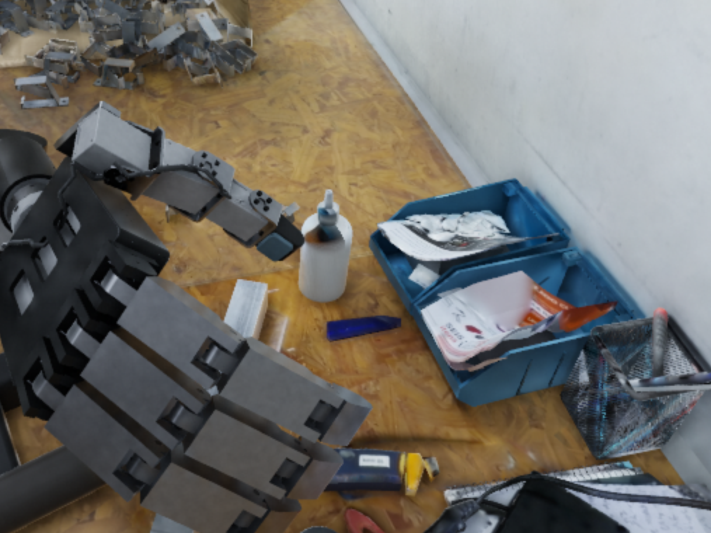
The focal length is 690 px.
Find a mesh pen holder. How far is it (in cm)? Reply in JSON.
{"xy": [620, 427], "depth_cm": 56.1}
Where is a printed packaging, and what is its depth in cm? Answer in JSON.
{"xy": [504, 298], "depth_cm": 65.9}
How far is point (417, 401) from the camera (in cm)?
63.5
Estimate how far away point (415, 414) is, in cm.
62.5
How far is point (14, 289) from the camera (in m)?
0.422
